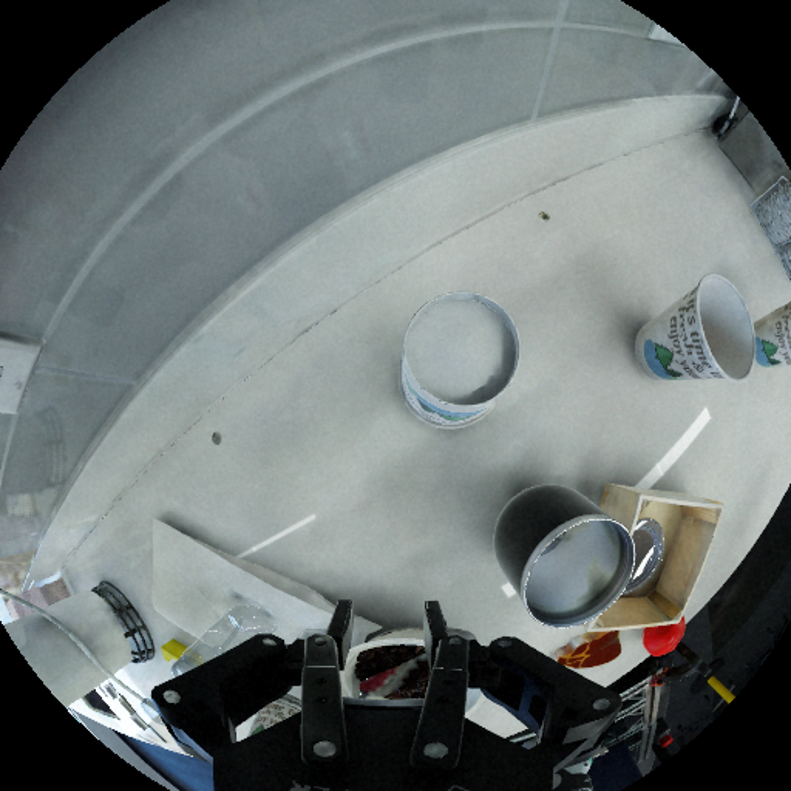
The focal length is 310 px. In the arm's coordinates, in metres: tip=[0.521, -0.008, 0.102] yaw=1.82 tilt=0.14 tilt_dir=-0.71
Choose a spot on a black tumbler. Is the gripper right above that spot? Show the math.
Black tumbler: pixel (555, 544)
Going straight down, the gripper lands at: (408, 529)
Error right in the image: about 0.138 m
Error up in the image: about -0.017 m
Image right, in the arm's axes = (cos(yaw), sin(yaw)) = (cos(1.82), sin(1.82)) = (-0.247, 0.969)
Image up, in the arm's axes = (-sin(yaw), cos(yaw)) = (-0.969, -0.247)
Move = error right * image right + error up * image up = 0.138 * (-0.247, 0.969) + (-0.017) * (-0.969, -0.247) = (-0.018, 0.138) m
New position = tip + move = (0.521, -0.008) + (-0.018, 0.138) = (0.503, 0.130) m
Length of the move = sqrt((-0.018)^2 + 0.138^2) = 0.139 m
Lined up (within 0.02 m)? 0.139 >= 0.02, so no
